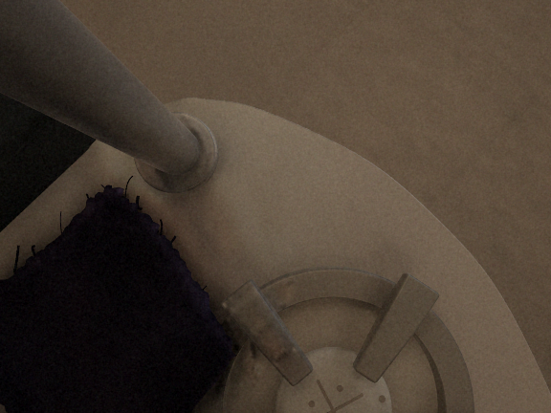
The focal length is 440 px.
I need the actual distance from the dark purple cloth @ (44, 347) to the point at (67, 392), not the on-screen one. No need to be exact. Answer in a sentence.
The distance separating the dark purple cloth @ (44, 347) and the point at (67, 392) is roughly 0.02 m.
Distance of the dark purple cloth @ (44, 347) from the lens? No need to be exact. Answer in a sentence.
The distance between the lens and the dark purple cloth @ (44, 347) is 0.21 m.
Which lies at a shorter distance from the camera: the point at (362, 253) or the point at (116, 81)? Answer in a sentence.
In the comparison between the point at (362, 253) and the point at (116, 81), the closer to the camera is the point at (116, 81).
How far from the camera would you say the point at (291, 306) is? No need to be exact. Answer in a sentence.
The z-distance from the camera to the point at (291, 306) is 0.22 m.
Please tell me the depth of the point at (188, 272) as seen from the camera. No need to be exact. Answer in a sentence.
The distance from the camera to the point at (188, 272) is 0.21 m.
Is the point at (67, 392) less than 0.35 m away from where the picture was taken?
yep
Distance of the point at (170, 329) from the lens? No need to be exact. Answer in a sentence.
The depth of the point at (170, 329) is 0.20 m.
